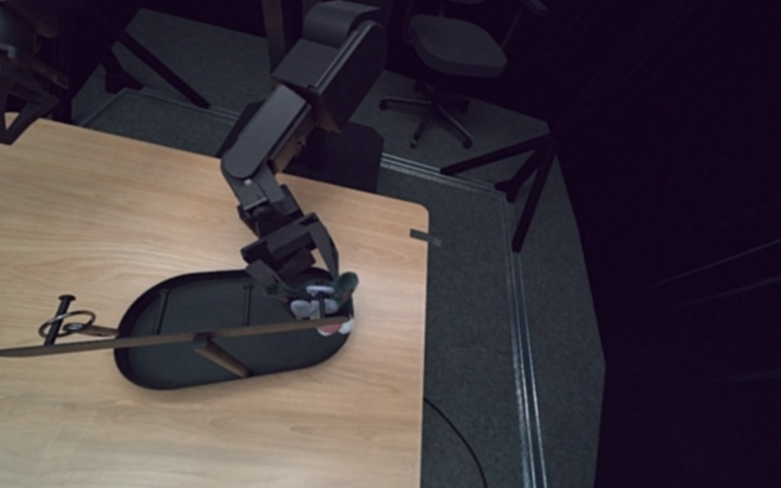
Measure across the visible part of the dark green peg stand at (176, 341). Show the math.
Real span ≈ 15.5 cm
Edges: (166, 279), (184, 391)
Span in pixels = √((184 - 166)² + (391 - 279)²) = 113 px
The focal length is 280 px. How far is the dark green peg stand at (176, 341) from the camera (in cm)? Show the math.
Depth = focal length × real span / span in pixels = 280 × 15.5 / 113 = 38.4 cm
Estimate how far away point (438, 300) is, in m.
1.194
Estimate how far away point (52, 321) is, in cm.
20.7
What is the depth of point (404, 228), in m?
0.556
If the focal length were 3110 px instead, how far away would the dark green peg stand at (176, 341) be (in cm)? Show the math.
Depth = focal length × real span / span in pixels = 3110 × 15.5 / 113 = 426.6 cm
